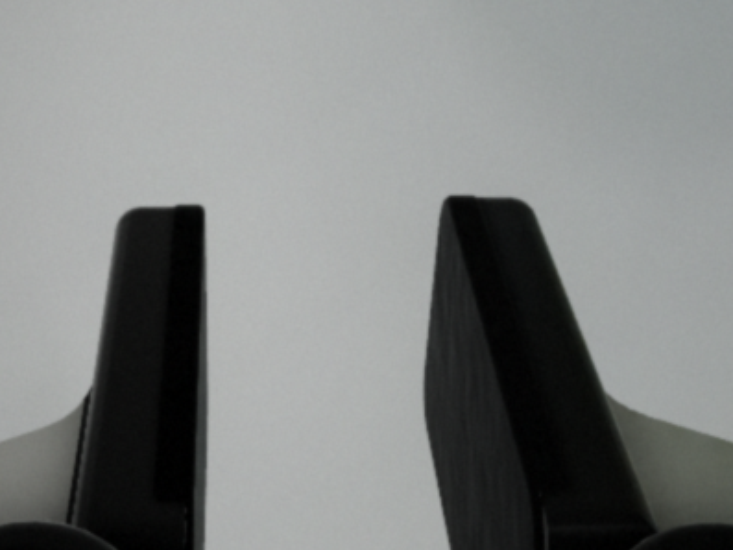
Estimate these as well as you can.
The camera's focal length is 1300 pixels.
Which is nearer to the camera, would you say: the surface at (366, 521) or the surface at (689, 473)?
The surface at (689, 473)
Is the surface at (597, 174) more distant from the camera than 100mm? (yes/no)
Yes
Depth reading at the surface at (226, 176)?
202mm
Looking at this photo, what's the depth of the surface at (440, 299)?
102mm
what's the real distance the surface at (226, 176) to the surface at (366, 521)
83mm
